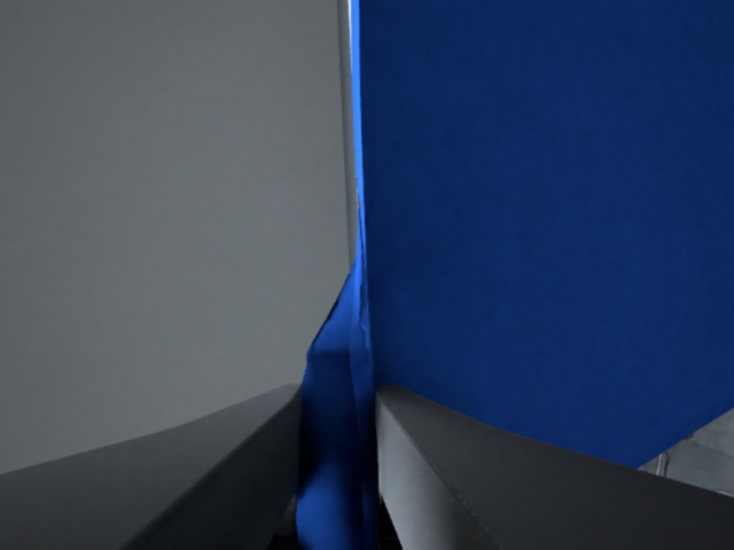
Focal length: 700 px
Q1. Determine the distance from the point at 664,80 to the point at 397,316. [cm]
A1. 6.4

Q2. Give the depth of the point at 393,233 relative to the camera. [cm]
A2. 8.3

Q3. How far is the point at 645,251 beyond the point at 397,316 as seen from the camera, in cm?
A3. 3.3

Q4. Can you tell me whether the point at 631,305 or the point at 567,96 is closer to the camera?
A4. point at 567,96

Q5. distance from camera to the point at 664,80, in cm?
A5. 11.5

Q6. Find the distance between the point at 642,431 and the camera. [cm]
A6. 13.3

